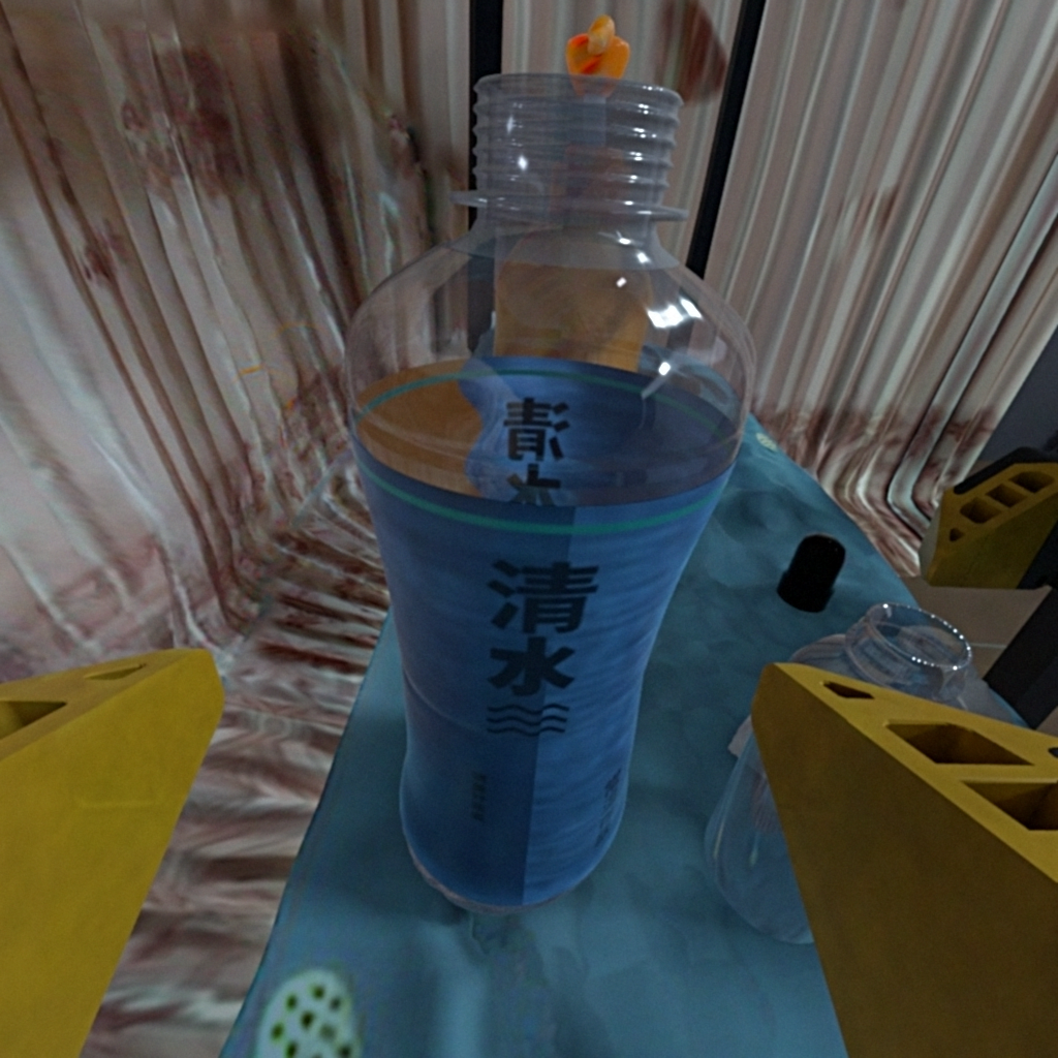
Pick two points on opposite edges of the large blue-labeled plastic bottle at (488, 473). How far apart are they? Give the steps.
Real span: about 7.4 cm
Edge pixels: (348, 428), (697, 540)
Apparent span = sqrt((697 - 348)^2 + (540 - 428)^2) = 367 px
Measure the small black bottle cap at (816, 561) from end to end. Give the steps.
Real span: about 5.1 cm
Edge pixels: (797, 608), (828, 535)
Apparent span = sqrt((828 - 797)^2 + (608 - 535)^2) = 79 px
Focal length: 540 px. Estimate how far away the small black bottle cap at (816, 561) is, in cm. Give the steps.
Depth = focal length * real span / apparent span = 540 * 5.1 / 79 = 34.9 cm
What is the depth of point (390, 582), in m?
0.129
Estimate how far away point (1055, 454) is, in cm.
21.5
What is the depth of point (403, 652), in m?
0.143
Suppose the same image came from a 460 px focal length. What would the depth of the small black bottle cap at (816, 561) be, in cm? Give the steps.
Depth = focal length * real span / apparent span = 460 * 5.1 / 79 = 29.7 cm
